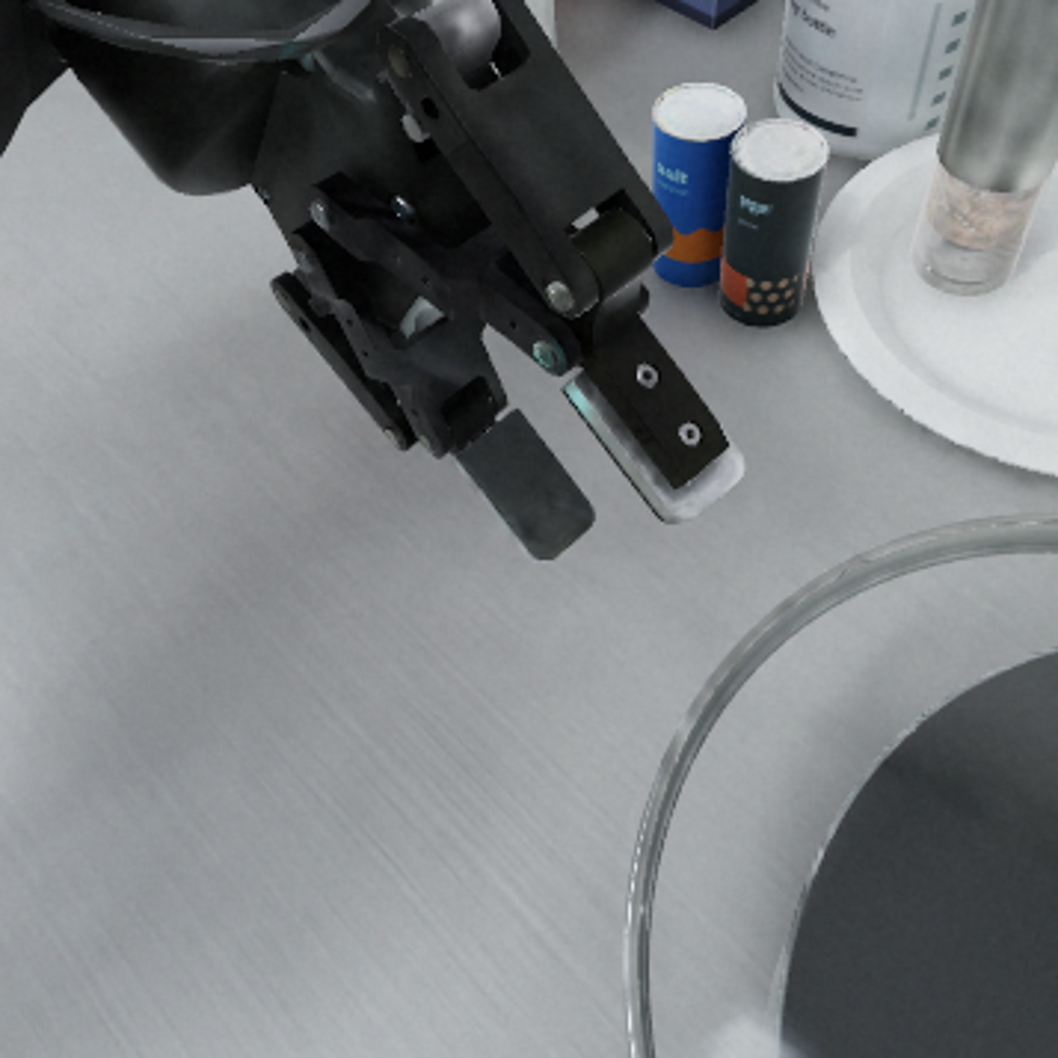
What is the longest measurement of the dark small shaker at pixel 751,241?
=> approx. 95 millimeters
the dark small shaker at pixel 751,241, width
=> approx. 39 millimeters
